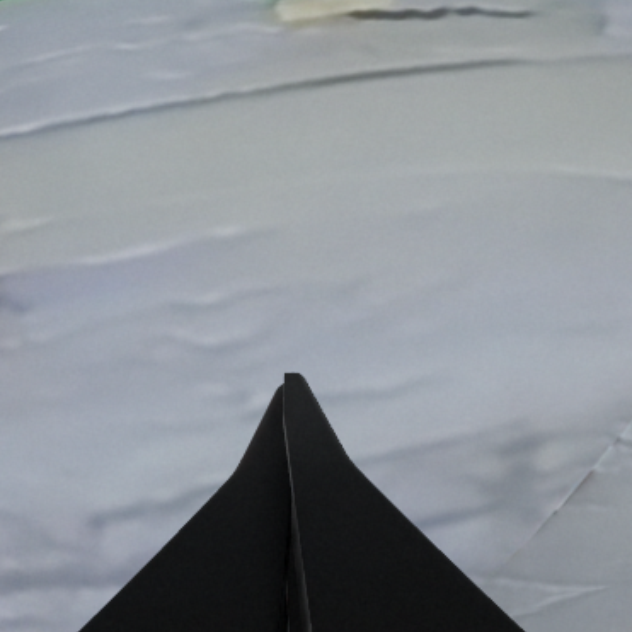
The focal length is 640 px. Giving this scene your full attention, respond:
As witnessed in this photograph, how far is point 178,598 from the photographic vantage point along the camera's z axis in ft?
0.18

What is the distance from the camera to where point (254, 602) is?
5.5cm

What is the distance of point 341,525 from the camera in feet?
0.21

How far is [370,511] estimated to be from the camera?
67mm

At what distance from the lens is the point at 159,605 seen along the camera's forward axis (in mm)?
54

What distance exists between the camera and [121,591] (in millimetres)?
55
